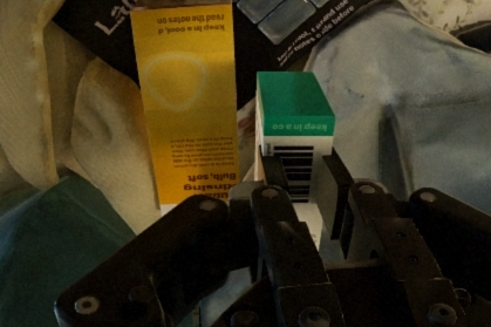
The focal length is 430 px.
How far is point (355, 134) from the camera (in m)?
0.233
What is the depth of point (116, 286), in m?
0.088
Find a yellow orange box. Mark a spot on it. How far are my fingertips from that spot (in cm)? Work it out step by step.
Where the fingertips would meet: pixel (293, 167), depth ≈ 17.2 cm
Yellow orange box: pixel (189, 53), depth ≈ 20.5 cm
Ahead = object depth − fingertip depth = 20.5 − 17.2 = 3.3 cm
Right of the fingertips ≈ -4.5 cm
Down from the fingertips ≈ -5.3 cm
Distance = √(ahead² + right² + down²) = √(3.3² + (-4.5)² + (-5.3)²) = 7.7 cm
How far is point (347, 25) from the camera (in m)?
0.230
